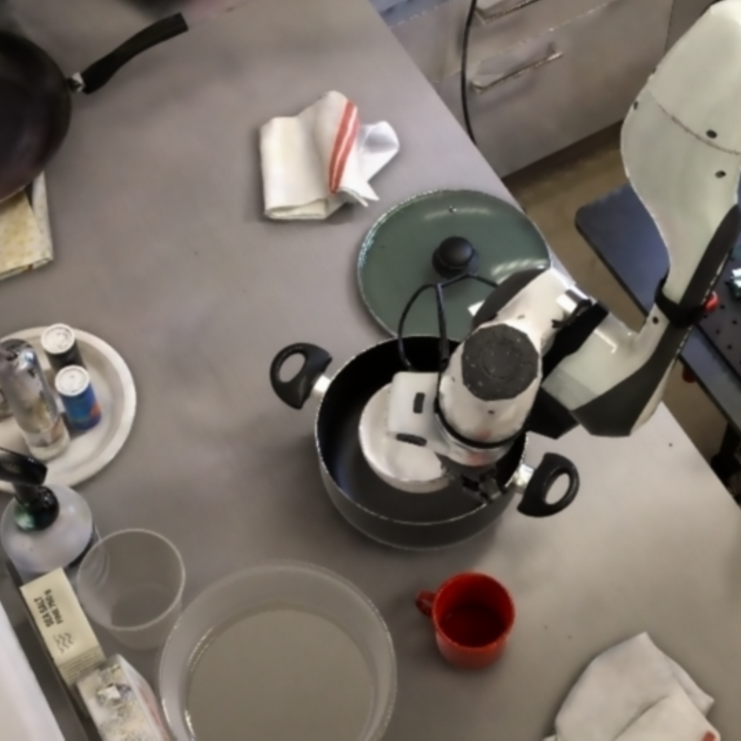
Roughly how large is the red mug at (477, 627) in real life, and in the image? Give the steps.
Actual size ≈ 10.8 cm
Edge pixels: (451, 578), (495, 660)
Size in pixels = √((495 - 451)² + (660 - 578)²) = 93 px
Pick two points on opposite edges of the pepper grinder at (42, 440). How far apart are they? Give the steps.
Actual size ≈ 4.9 cm
Edge pixels: (27, 446), (67, 432)
Size in pixels = √((67 - 27)² + (446 - 432)²) = 42 px
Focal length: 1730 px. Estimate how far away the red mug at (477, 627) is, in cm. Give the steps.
Depth = focal length × actual size / size in pixels = 1730 × 10.8 / 93 = 200.9 cm
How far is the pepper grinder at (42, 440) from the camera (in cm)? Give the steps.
Depth = focal length × actual size / size in pixels = 1730 × 4.9 / 42 = 201.8 cm
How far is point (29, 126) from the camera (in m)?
2.348
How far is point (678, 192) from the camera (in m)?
1.487
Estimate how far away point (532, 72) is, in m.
3.018
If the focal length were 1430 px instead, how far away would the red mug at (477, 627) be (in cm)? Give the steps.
Depth = focal length × actual size / size in pixels = 1430 × 10.8 / 93 = 166.1 cm
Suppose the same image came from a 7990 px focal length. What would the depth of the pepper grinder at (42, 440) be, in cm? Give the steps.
Depth = focal length × actual size / size in pixels = 7990 × 4.9 / 42 = 932.2 cm
